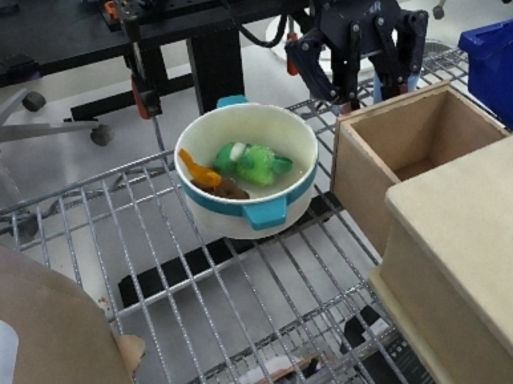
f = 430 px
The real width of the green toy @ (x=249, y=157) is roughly 1.6 in.
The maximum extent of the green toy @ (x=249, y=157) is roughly 2.7 in.
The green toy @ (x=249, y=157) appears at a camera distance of 16.0 in.
